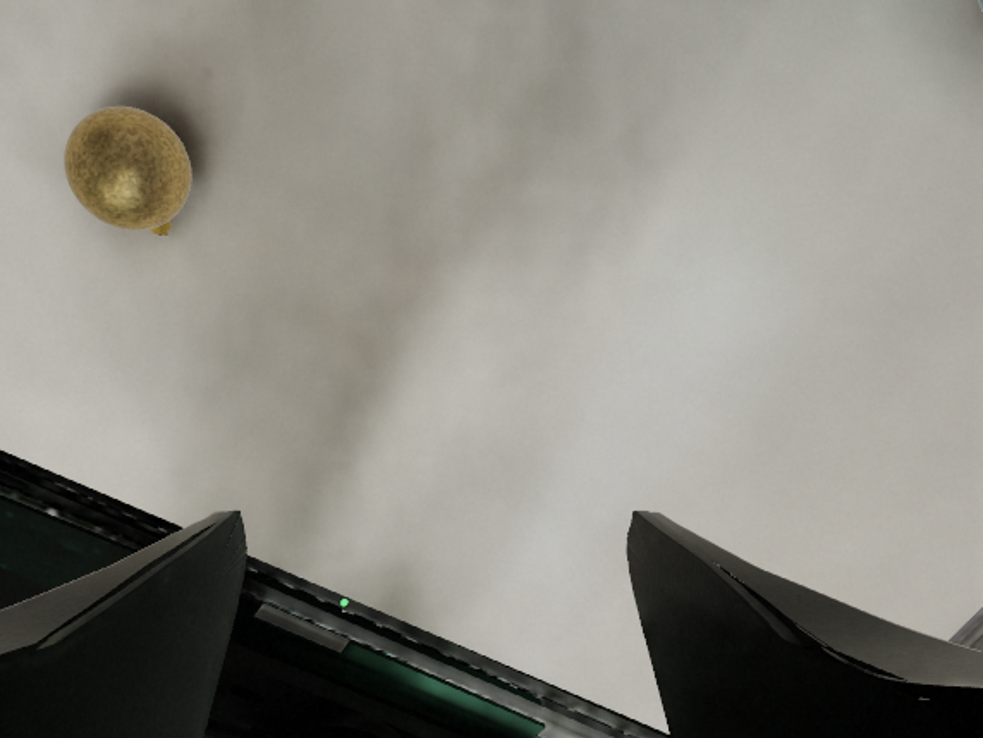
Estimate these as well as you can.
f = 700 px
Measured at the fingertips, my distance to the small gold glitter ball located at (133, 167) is 15.2 centimeters.
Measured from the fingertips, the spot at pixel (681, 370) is 17.2 centimeters away.
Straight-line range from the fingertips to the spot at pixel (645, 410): 16.8 centimeters.
